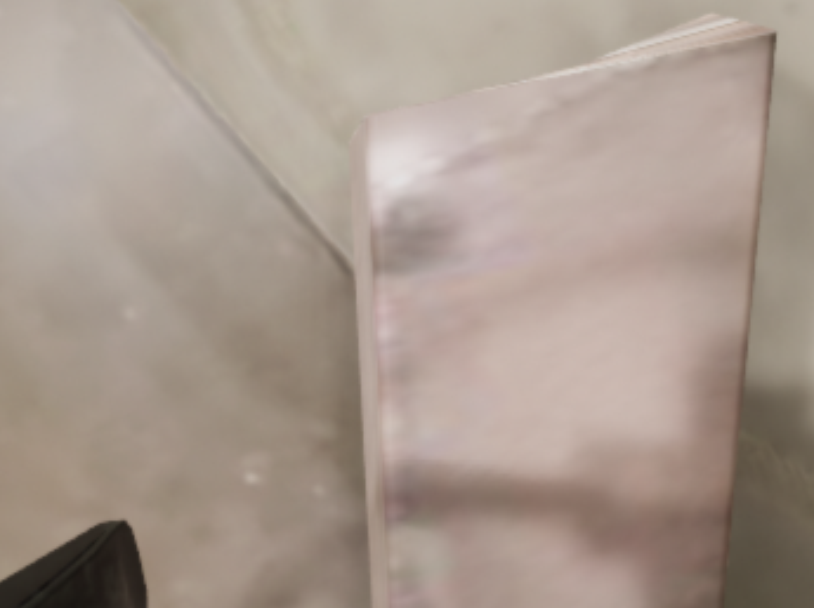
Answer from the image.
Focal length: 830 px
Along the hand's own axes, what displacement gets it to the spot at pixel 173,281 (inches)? left by 3.2 inches / down by 0.6 inches / forward by 4.1 inches
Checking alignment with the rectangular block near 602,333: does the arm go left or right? right
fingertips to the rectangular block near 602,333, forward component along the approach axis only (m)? 0.043 meters
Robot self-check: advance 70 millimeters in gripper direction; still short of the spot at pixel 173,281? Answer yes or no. yes
